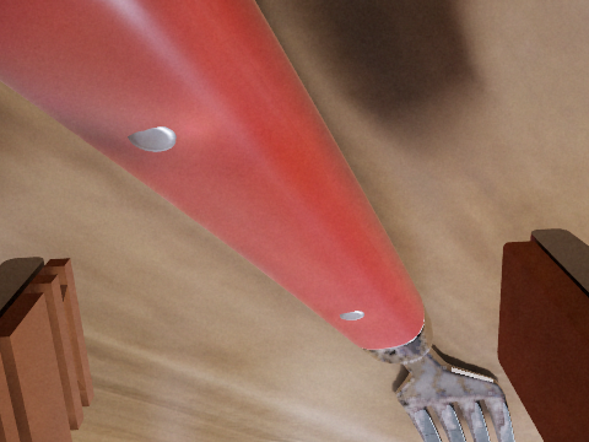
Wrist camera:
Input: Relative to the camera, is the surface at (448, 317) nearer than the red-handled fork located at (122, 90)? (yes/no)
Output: No
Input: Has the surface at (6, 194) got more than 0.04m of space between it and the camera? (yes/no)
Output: Yes
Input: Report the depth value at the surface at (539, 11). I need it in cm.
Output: 6.4cm
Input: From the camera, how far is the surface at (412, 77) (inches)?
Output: 2.8in
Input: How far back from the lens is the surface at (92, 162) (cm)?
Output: 8.2cm
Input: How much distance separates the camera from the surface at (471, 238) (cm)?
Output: 10.2cm
